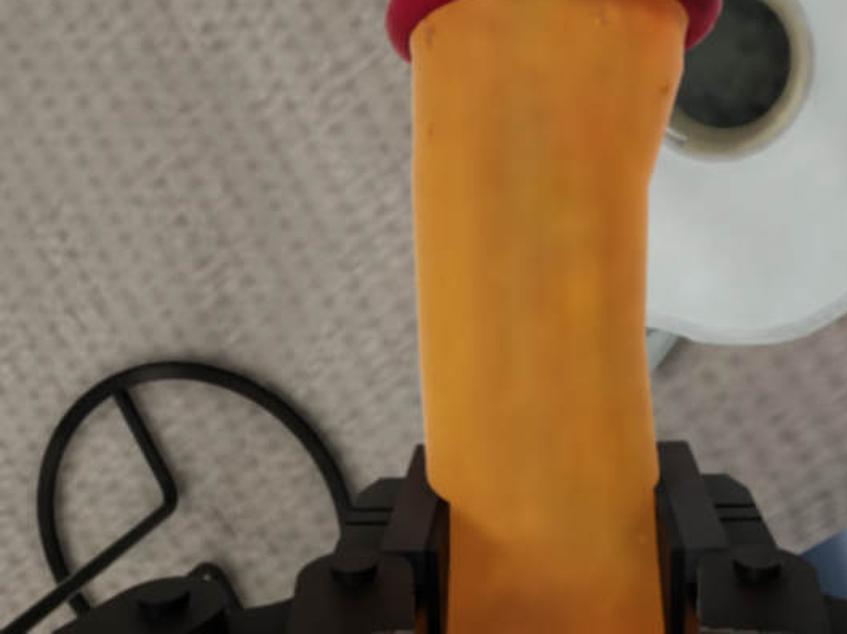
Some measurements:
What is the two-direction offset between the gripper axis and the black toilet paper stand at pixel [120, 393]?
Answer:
157 millimetres left / 59 millimetres down
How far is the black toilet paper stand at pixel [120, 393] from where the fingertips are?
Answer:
Approximately 292 millimetres
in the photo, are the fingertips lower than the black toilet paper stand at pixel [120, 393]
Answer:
Yes
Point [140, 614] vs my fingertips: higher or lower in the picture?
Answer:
Lower
